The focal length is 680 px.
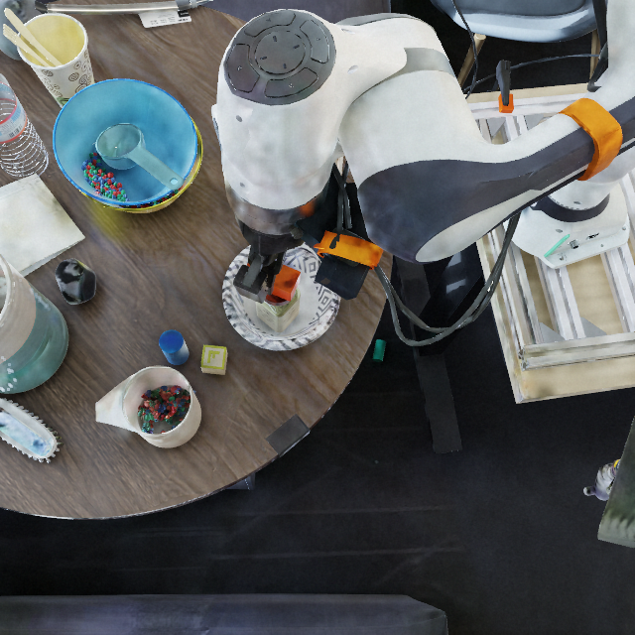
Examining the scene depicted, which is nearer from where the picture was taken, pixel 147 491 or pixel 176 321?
pixel 147 491

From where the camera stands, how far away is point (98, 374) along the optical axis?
0.854 meters

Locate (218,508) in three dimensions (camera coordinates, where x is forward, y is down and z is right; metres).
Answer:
(1.792, 0.505, -0.261)

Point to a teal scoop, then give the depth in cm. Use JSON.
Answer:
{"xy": [127, 149], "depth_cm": 91.5}

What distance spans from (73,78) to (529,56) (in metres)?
1.857

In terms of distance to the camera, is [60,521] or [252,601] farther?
[60,521]

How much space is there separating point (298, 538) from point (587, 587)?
30.67 inches

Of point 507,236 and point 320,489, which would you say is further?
point 320,489

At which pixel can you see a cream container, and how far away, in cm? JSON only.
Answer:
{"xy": [129, 395], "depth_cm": 77.1}

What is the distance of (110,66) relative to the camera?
998mm

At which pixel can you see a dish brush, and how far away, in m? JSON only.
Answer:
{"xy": [21, 431], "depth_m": 0.761}

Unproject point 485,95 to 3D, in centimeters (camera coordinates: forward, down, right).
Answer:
(133.7, -43.8, 33.2)

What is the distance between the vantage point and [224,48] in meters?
1.022

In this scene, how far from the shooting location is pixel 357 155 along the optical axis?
475mm

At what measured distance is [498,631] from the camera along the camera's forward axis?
1746mm

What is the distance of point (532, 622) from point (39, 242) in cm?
155.0

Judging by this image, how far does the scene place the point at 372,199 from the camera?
462 millimetres

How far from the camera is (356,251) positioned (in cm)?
56.3

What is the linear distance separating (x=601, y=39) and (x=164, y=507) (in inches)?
45.56

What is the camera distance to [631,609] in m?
1.785
